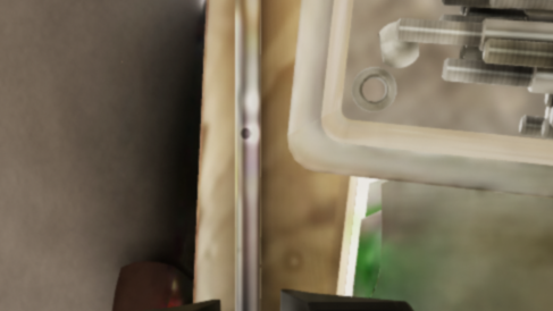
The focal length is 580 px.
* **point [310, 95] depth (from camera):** 10.2 centimetres
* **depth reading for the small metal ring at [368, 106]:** 17.0 centimetres
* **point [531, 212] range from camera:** 13.7 centimetres
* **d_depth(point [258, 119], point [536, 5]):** 3.7 centimetres
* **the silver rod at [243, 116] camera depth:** 17.8 centimetres
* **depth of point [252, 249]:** 18.0 centimetres
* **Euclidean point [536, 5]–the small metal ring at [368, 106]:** 5.1 centimetres
